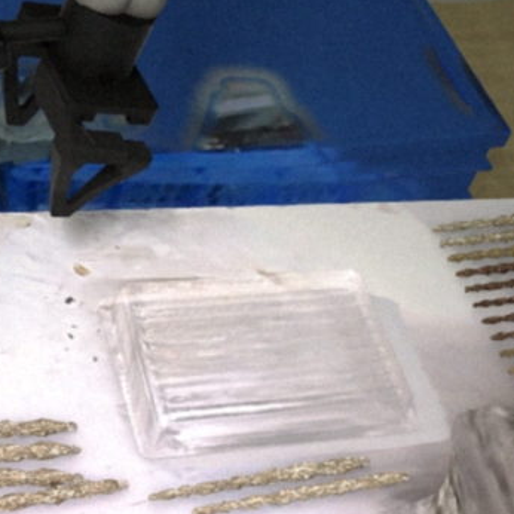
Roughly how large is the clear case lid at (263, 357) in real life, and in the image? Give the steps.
True span ≈ 19.6 cm
Opposite edges: (117, 373), (390, 345)
Span in the image = sqrt((390 - 117)^2 + (373 - 345)^2) = 274 px
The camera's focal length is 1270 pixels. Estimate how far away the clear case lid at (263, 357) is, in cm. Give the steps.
Distance from the camera = focal length * true span / span in the image = 1270 * 19.6 / 274 = 90.8 cm
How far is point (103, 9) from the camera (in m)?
0.77
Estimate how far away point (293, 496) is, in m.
0.84
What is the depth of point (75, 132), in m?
0.79
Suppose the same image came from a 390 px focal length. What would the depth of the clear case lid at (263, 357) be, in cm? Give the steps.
Distance from the camera = focal length * true span / span in the image = 390 * 19.6 / 274 = 27.9 cm
